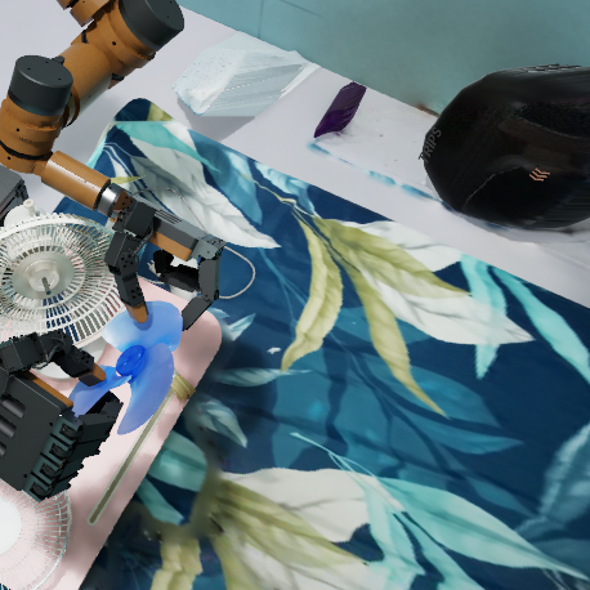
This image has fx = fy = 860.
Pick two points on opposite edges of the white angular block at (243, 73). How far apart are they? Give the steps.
Actual span ≈ 20.7 cm
Edges: (220, 43), (268, 106)
Span in the image = √((268 − 220)² + (106 − 43)²) = 79 px
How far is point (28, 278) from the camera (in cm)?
133.0
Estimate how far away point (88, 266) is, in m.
1.362
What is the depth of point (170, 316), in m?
1.142
